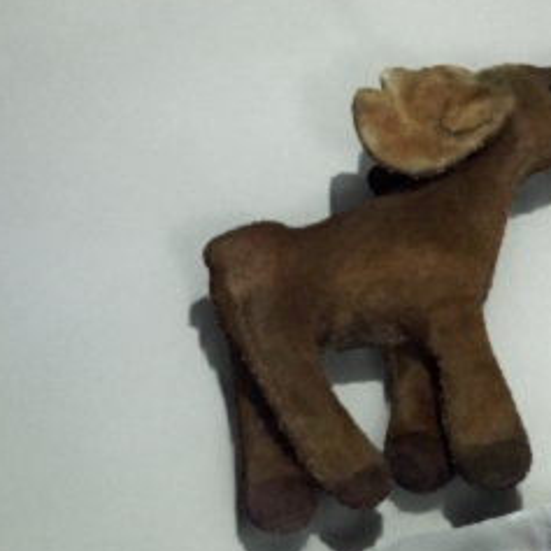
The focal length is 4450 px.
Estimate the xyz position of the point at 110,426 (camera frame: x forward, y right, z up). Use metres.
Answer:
(1.751, -0.065, -0.059)

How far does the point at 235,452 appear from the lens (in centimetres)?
174.3

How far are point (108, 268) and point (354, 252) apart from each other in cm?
11.5

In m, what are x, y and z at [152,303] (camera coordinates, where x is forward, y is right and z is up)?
(1.772, -0.049, -0.011)

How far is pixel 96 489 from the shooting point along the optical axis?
1740 millimetres

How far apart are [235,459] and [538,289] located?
13.9 centimetres

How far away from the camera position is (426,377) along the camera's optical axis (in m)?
1.730

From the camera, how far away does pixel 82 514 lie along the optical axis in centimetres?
173.6

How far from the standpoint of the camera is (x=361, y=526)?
1.728 m

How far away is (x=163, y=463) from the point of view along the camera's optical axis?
5.719 feet

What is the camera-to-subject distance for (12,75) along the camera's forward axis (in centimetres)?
181.8

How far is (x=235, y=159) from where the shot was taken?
1.797m

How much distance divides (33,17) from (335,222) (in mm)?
178

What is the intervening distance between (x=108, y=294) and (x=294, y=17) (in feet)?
0.470
